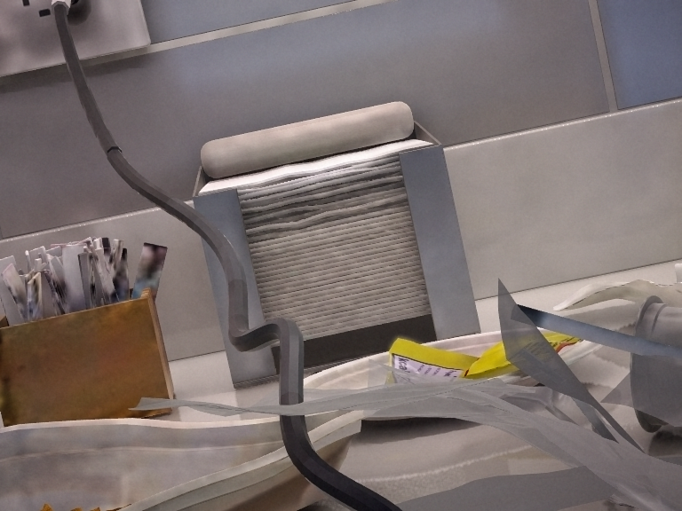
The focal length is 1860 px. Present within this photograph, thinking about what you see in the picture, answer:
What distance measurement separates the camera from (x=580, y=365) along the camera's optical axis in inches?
33.69

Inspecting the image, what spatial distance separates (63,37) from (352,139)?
0.631 ft

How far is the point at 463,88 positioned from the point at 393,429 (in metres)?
0.425

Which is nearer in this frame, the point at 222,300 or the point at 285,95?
the point at 222,300

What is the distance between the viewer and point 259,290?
1.004 m

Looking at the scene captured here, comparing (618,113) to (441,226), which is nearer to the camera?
(441,226)

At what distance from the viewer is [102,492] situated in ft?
2.433

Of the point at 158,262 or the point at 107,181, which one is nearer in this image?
the point at 158,262

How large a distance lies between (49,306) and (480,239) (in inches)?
12.08

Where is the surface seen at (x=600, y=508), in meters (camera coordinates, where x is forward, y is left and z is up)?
(0.589, -0.082, -0.080)

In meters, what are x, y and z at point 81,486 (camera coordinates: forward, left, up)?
(0.745, 0.104, -0.093)

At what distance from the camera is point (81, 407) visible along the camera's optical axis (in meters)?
0.964

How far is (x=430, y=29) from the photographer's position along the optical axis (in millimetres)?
1173

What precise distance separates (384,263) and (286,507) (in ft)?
1.171

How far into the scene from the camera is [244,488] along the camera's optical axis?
641 millimetres

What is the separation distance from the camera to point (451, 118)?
46.38 inches

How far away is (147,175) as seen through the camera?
1192 mm
